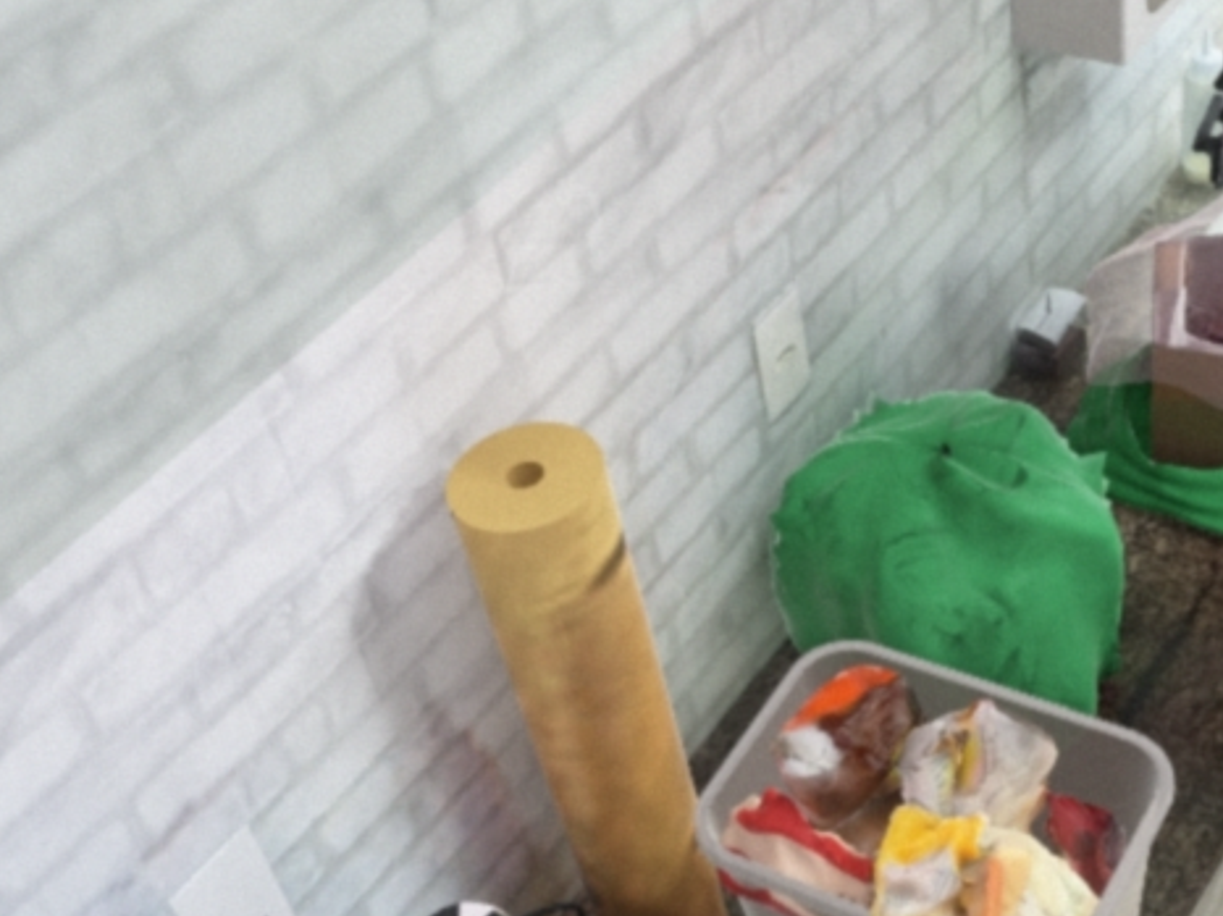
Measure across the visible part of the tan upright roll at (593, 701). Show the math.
Real size ≈ 11.8 cm
Opposite edges: (525, 721), (663, 682)
Size in the image = √((663 − 525)² + (721 − 682)²) = 143 px
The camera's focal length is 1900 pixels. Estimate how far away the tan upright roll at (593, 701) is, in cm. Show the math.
Distance from the camera = focal length × real size ÷ size in the image = 1900 × 11.8 ÷ 143 = 156.8 cm
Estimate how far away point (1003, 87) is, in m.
2.089
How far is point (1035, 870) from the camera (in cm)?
163.4
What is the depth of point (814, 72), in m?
1.758
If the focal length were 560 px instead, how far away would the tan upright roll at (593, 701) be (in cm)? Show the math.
Distance from the camera = focal length × real size ÷ size in the image = 560 × 11.8 ÷ 143 = 46.2 cm
